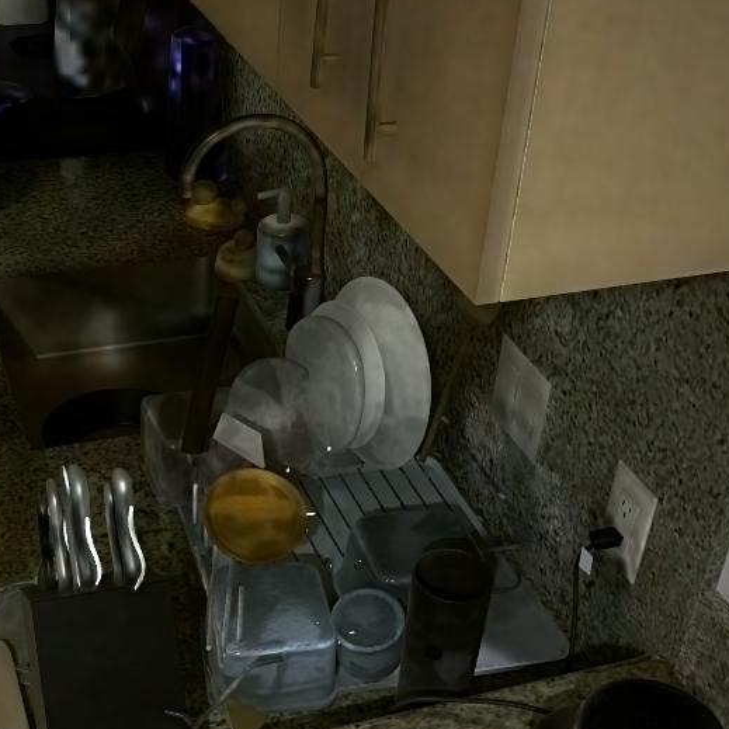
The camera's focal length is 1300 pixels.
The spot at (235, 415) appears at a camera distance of 5 feet.
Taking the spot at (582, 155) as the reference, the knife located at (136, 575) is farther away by 1 foot.
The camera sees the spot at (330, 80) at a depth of 4 feet.
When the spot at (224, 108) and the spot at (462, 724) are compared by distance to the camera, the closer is the spot at (462, 724).
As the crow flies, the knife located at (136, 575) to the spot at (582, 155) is 2 feet.
